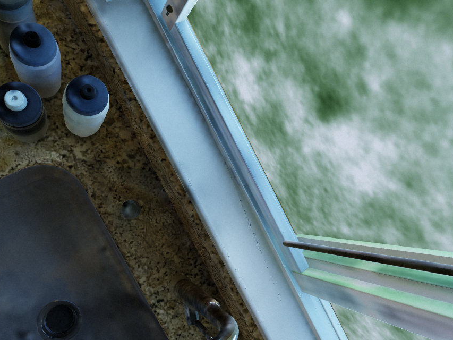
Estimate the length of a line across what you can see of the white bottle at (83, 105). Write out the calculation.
Actual size ≈ 7.6 cm
Edges: (62, 105), (109, 105)
Size in the image = 109 - 62 = 47 px
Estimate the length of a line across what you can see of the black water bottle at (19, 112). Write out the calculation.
Actual size ≈ 7.2 cm
Edges: (0, 122), (41, 101)
Size in the image = √((41 - 0)² + (122 - 101)²) = 46 px
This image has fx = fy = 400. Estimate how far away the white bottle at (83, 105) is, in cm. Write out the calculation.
Depth = focal length × actual size / size in the image = 400 × 7.6 / 47 = 64.7 cm
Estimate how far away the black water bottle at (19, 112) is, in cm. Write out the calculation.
Depth = focal length × actual size / size in the image = 400 × 7.2 / 46 = 62.6 cm
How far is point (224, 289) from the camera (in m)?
0.866
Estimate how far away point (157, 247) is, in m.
0.881
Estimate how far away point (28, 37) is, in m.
0.600
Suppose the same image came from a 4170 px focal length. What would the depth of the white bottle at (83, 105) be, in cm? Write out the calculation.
Depth = focal length × actual size / size in the image = 4170 × 7.6 / 47 = 674.3 cm
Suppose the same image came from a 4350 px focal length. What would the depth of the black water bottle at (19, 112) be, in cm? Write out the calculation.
Depth = focal length × actual size / size in the image = 4350 × 7.2 / 46 = 680.9 cm
